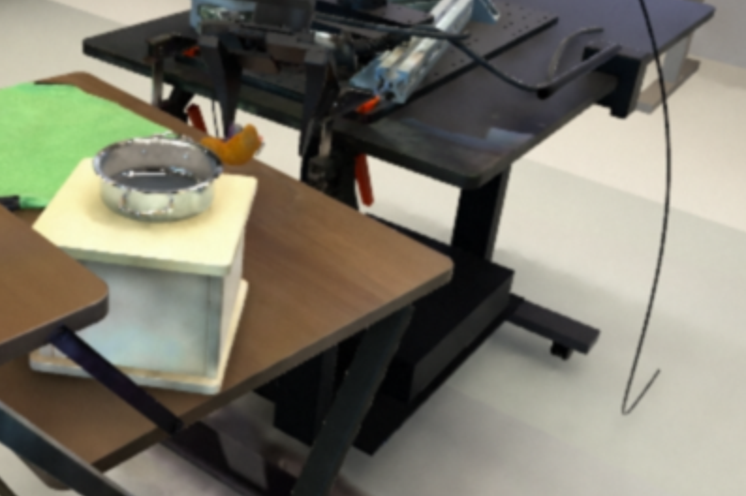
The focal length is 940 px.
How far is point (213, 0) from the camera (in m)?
1.285
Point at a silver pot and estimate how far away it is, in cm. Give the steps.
Pixel: (136, 164)
Edge pixels: (99, 189), (223, 167)
Size in pixels = √((223 - 99)² + (189 - 167)²) = 126 px
Real size ≈ 9.5 cm
Distance = focal length × real size / size in pixels = 940 × 9.5 / 126 = 70.9 cm
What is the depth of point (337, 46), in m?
1.174
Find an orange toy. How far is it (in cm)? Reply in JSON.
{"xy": [235, 139], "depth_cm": 91.2}
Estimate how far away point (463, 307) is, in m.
1.762
